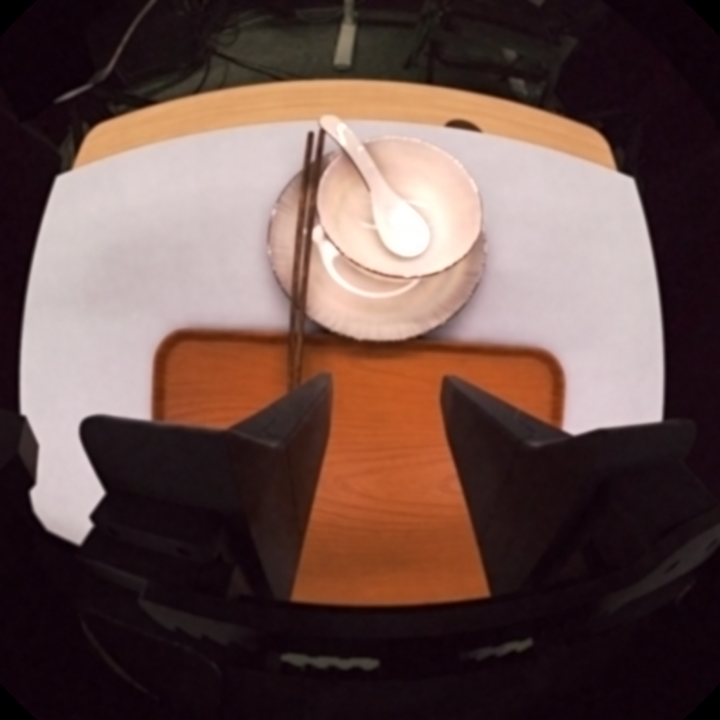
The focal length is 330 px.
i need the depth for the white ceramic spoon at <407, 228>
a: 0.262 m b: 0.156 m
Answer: a
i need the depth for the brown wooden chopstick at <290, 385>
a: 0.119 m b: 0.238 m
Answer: b
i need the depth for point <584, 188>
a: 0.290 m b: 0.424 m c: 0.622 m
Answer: a
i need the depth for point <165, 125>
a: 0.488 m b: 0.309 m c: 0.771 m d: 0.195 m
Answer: b
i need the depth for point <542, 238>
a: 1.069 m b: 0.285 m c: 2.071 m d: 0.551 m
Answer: b
